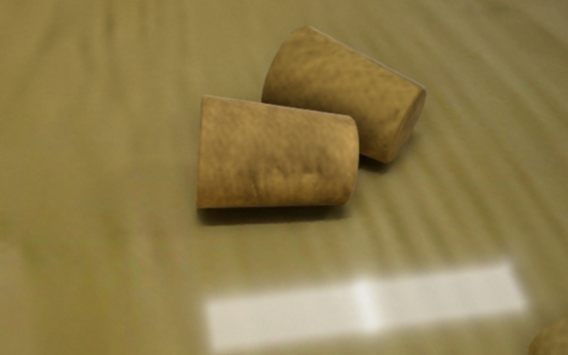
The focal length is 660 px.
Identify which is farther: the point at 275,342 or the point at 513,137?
the point at 513,137

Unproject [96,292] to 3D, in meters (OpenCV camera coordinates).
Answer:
(-0.035, 0.021, 0.118)

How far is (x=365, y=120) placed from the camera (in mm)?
138

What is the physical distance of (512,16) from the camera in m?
0.201

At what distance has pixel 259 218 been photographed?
13.5 centimetres

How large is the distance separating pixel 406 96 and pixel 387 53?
49 mm

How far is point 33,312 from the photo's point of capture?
114mm

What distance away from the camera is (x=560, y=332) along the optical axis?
9.9 centimetres

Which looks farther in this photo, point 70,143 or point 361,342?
point 70,143

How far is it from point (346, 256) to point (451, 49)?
8.3cm

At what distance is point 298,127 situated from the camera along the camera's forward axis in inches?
4.94

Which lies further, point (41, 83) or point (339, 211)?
point (41, 83)

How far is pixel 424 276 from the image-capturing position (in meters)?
0.126

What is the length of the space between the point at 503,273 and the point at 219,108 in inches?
2.45

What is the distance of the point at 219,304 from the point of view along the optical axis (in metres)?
0.118

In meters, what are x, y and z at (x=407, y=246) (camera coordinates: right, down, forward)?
(0.024, 0.014, 0.131)

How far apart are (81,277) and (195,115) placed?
5.4cm
